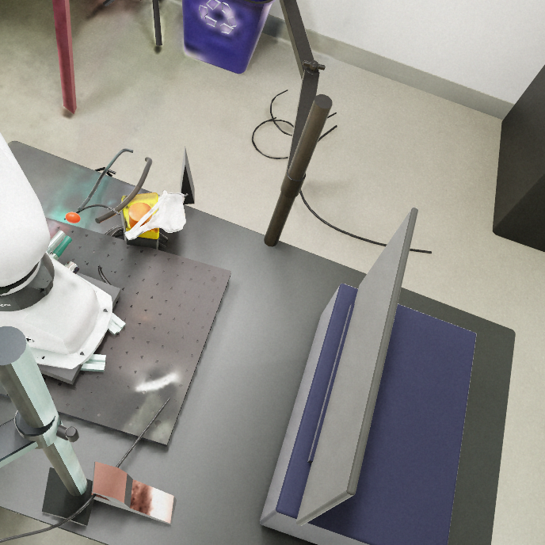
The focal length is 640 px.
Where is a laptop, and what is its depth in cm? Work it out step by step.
Position in the image: (374, 429)
Opposite edges: (308, 358), (466, 405)
Span in the image = sqrt((466 - 308)**2 + (405 - 358)**2) = 165 px
True span ~ 26.4 cm
Depth = focal length * true span / span in the image = 640 * 26.4 / 165 = 102.4 cm
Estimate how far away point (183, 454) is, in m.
1.014
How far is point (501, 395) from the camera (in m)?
1.199
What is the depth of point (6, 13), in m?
2.428
